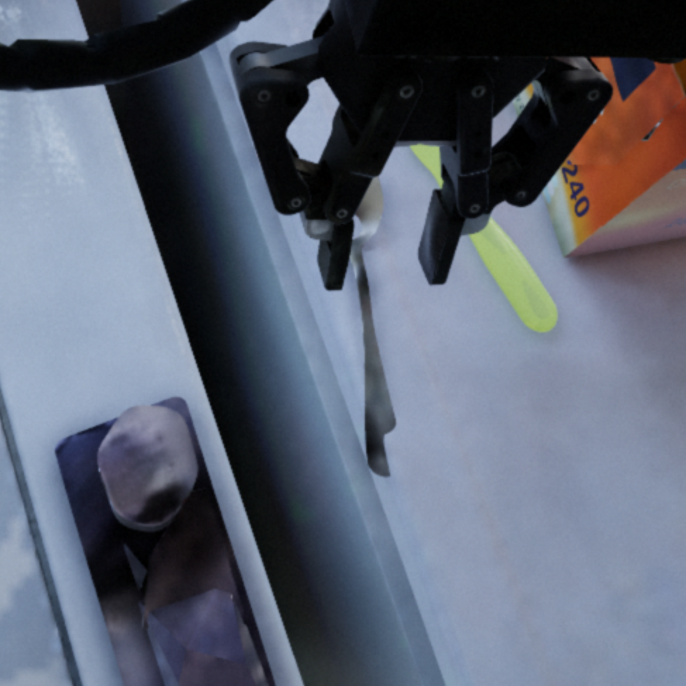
### For this photo, is the spot at column 138, row 459 or the yellow-green utensil at column 499, row 245 closer to the camera? Answer in a sentence.
That's the spot at column 138, row 459.

### For this photo, is the spot at column 127, row 30 or the spot at column 99, row 592 closer to the camera? Answer in a sentence.
That's the spot at column 127, row 30.

### Can you tell how far the metal spoon at column 382, row 417 is from the camera? Answer in a sentence.
It's about 413 mm away.

### depth from camera for the spot at column 257, row 220
Tell me briefly.
About 466 mm from the camera.

### Estimate the distance from the camera to the spot at column 589, row 233. Tell me briefly.
Roughly 434 mm from the viewpoint.

### Could you estimate how far the spot at column 409, row 266 is from the camera? Answer in a sentence.
The camera is 442 mm from the spot at column 409, row 266.

### Quick one: depth of the spot at column 590, row 533? Answer in a sentence.
The spot at column 590, row 533 sits about 424 mm away.

